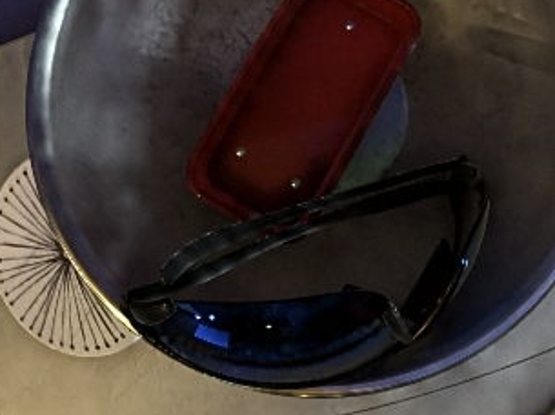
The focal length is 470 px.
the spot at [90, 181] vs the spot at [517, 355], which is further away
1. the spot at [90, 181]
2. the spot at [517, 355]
2
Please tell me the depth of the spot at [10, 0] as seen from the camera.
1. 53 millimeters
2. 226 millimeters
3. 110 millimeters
2
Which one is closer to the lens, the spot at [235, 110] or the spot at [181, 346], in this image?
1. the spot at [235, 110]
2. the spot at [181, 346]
2
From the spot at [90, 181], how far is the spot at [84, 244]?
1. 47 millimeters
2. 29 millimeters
2
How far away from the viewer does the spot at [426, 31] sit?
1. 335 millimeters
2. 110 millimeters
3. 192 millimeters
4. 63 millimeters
3
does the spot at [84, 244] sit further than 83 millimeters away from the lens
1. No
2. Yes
2
